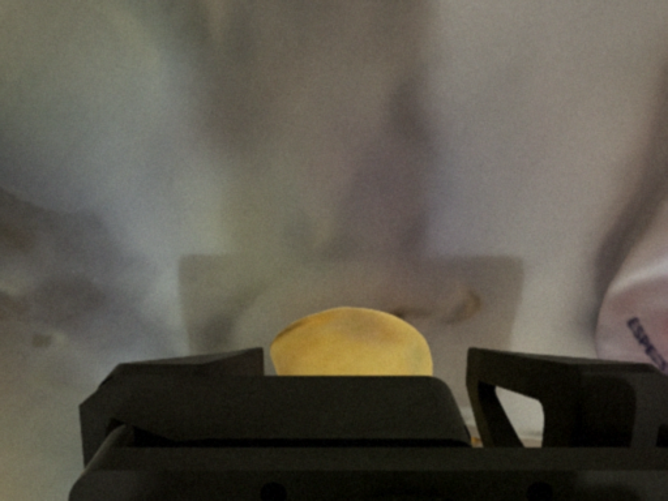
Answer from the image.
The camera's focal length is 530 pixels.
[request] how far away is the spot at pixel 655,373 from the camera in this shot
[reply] 10.7 cm
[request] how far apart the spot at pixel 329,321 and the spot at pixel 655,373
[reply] 10.0 cm
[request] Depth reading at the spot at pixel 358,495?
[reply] 8.0 cm
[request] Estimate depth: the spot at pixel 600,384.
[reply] 10.7 cm
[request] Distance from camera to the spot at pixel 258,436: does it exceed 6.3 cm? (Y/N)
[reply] Y
